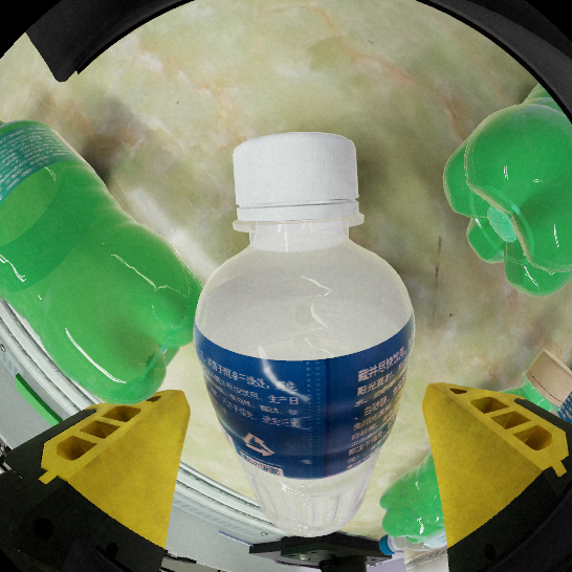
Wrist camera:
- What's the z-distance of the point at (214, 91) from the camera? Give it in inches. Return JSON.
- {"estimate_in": 3.2}
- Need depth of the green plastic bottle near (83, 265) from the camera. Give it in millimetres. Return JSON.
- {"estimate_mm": 54}
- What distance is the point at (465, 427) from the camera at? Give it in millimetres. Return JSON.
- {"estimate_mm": 57}
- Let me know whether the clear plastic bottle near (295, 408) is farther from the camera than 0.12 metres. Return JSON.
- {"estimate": false}
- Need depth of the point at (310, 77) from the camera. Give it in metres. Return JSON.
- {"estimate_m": 0.077}
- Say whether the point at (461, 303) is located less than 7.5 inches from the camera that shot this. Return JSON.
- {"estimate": true}
